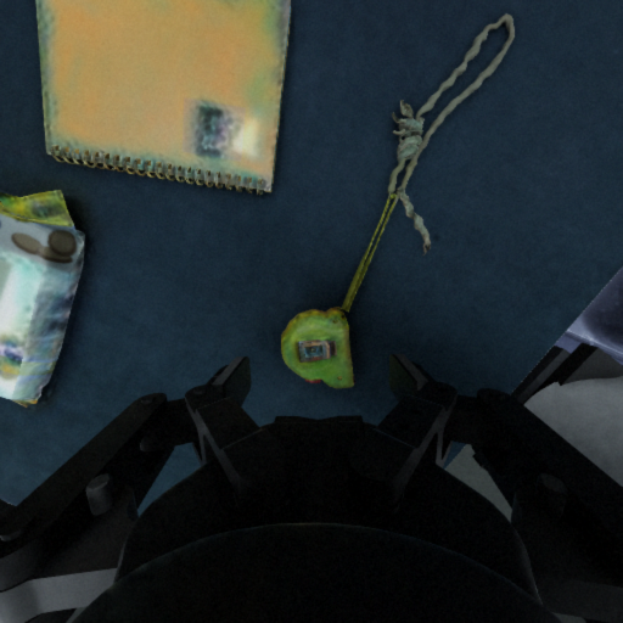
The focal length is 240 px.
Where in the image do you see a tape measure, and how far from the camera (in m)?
[327, 359], 0.222 m

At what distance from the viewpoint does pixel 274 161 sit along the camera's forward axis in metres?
0.220

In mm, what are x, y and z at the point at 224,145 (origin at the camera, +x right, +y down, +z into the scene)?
(-77, -147, 210)

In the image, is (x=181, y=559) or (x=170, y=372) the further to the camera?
(x=170, y=372)

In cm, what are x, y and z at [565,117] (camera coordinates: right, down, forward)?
(22.2, -17.0, 20.8)

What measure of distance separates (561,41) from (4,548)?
40.9 cm

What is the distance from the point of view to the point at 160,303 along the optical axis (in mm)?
251

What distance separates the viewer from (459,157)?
0.217 meters

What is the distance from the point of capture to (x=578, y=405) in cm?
22.4

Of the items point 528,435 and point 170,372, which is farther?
point 170,372

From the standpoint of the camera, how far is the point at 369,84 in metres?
0.207

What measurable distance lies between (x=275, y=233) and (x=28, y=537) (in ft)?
0.734

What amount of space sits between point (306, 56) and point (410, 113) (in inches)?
4.04

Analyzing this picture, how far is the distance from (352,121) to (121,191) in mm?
228

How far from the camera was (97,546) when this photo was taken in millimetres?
52

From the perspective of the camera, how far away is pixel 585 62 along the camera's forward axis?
20.0 cm

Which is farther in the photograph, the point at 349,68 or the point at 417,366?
the point at 349,68

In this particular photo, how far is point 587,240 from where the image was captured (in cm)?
22.8
